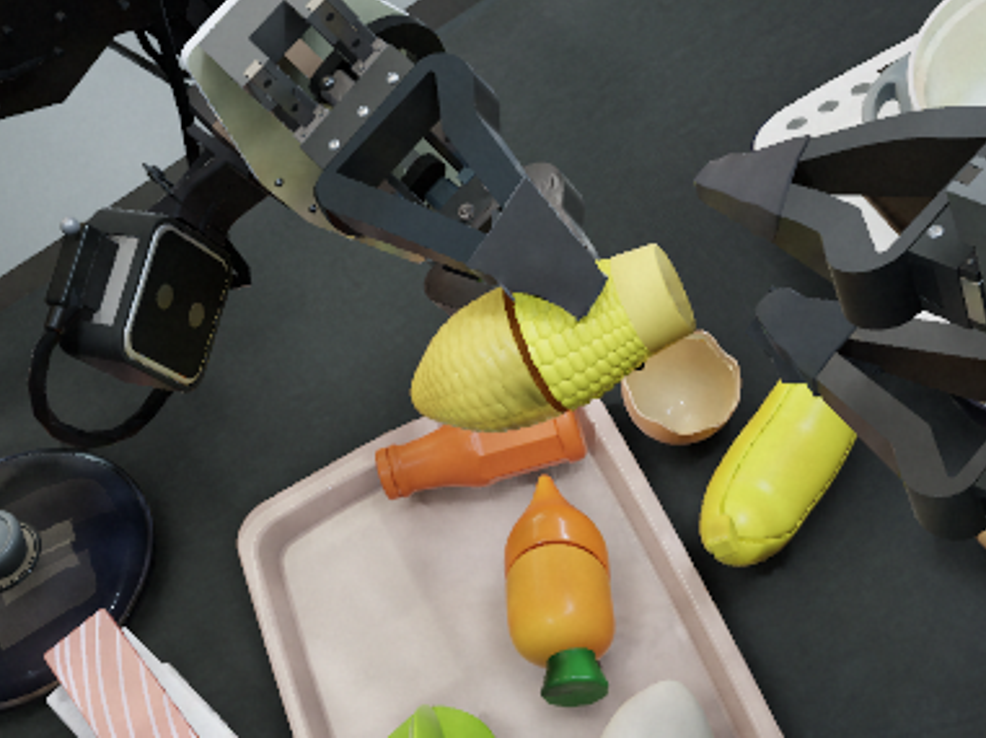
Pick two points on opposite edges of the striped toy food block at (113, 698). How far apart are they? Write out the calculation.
Physical size ≈ 2.7 cm
Endpoints: (85, 719), (152, 670)
Size in pixels = √((152 − 85)² + (719 − 670)²) = 83 px
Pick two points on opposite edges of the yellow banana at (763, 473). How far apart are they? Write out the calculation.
Physical size ≈ 3.4 cm
Endpoints: (729, 449), (812, 509)
Size in pixels = √((812 − 729)² + (509 − 449)²) = 102 px
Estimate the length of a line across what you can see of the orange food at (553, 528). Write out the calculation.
Physical size ≈ 2.9 cm
Endpoints: (513, 528), (597, 528)
Size in pixels = 597 − 513 = 84 px
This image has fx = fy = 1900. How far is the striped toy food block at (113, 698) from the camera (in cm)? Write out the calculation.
Distance = focal length × physical size / size in pixels = 1900 × 2.7 / 83 = 61.8 cm
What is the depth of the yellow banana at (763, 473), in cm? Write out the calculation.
Distance = focal length × physical size / size in pixels = 1900 × 3.4 / 102 = 63.3 cm
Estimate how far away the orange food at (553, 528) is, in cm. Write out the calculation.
Distance = focal length × physical size / size in pixels = 1900 × 2.9 / 84 = 65.6 cm
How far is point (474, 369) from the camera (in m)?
0.50
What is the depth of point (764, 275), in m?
0.74
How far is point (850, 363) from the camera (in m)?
0.48
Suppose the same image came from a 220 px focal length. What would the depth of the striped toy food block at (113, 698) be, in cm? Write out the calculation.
Distance = focal length × physical size / size in pixels = 220 × 2.7 / 83 = 7.2 cm
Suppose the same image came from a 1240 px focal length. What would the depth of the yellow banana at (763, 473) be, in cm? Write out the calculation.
Distance = focal length × physical size / size in pixels = 1240 × 3.4 / 102 = 41.3 cm
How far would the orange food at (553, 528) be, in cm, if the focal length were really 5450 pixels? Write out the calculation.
Distance = focal length × physical size / size in pixels = 5450 × 2.9 / 84 = 188.2 cm
